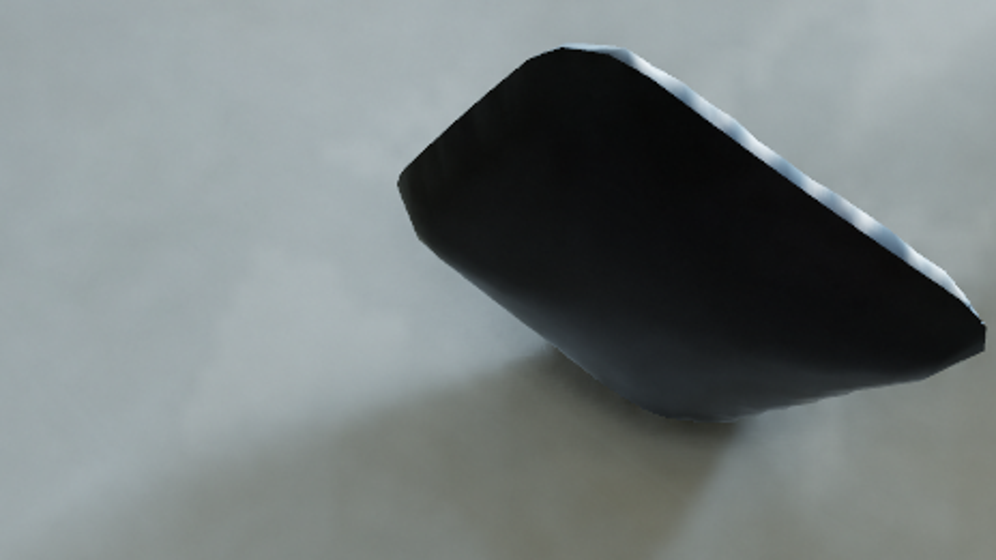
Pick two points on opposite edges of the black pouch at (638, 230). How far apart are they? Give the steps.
Actual size ~ 9.5 cm
Edges: (468, 109), (863, 390)
Apparent size = sqrt((863 - 468)**2 + (390 - 109)**2) = 485 px
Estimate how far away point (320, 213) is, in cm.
30.9
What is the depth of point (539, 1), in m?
0.335
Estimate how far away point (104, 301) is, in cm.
29.9
